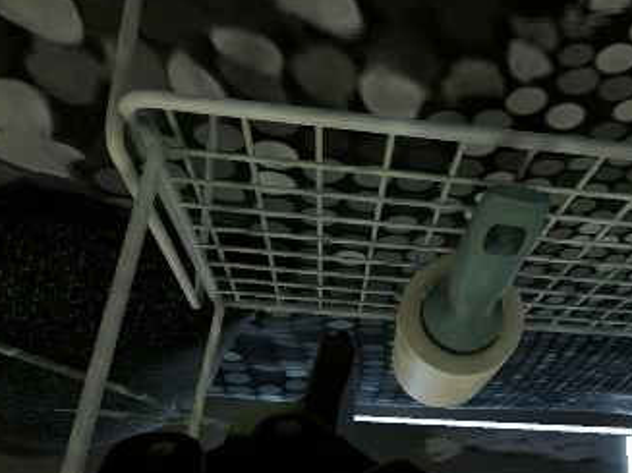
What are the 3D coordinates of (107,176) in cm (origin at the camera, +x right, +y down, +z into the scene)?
(-16.8, -4.8, 61.7)

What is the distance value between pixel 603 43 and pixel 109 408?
68.8 centimetres

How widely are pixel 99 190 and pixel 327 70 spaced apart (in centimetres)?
26.2

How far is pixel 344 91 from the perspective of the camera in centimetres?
48.7

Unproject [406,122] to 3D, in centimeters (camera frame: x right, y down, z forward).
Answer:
(3.3, -4.0, 25.3)

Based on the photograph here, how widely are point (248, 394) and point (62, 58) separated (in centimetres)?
82.7

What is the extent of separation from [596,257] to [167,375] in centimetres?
47.5

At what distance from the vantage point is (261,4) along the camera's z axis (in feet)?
1.414

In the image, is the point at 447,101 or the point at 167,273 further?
the point at 167,273

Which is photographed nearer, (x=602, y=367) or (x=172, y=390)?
(x=172, y=390)

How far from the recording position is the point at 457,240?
676 mm

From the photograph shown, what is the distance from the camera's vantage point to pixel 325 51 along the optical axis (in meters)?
0.455

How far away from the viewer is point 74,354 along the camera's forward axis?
2.306ft

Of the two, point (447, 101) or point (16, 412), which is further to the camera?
point (16, 412)

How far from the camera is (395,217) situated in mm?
641

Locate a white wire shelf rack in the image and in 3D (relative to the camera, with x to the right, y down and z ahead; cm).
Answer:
(120,286), at (-6.4, 1.7, 24.6)

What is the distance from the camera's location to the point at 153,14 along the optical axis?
451mm

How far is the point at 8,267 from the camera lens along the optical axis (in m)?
0.621
